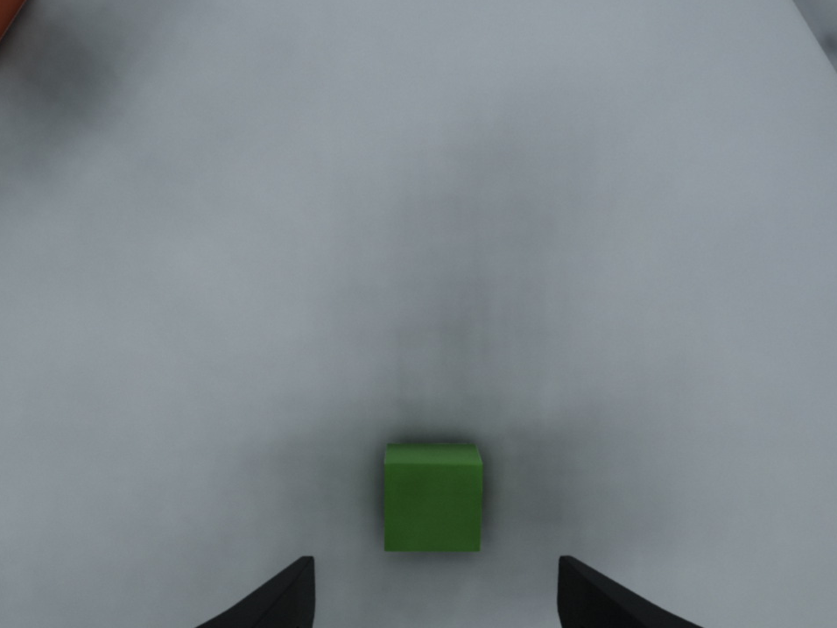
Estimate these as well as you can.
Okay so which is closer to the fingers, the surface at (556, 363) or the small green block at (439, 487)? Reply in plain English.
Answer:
It's the small green block at (439, 487) that's closer.
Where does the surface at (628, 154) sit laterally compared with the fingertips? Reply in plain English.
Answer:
It's 59 millimetres to the right.
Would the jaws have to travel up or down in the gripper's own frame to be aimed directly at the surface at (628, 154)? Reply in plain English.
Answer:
Go up.
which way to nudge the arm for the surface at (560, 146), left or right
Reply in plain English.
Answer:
Right, that's it.
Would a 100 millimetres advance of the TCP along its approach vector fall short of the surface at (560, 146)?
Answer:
No.
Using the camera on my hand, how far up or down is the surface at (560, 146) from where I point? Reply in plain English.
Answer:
It's 108 millimetres up.
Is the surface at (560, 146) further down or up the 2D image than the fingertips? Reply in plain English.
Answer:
In the 2D image, the surface at (560, 146) appears further up.
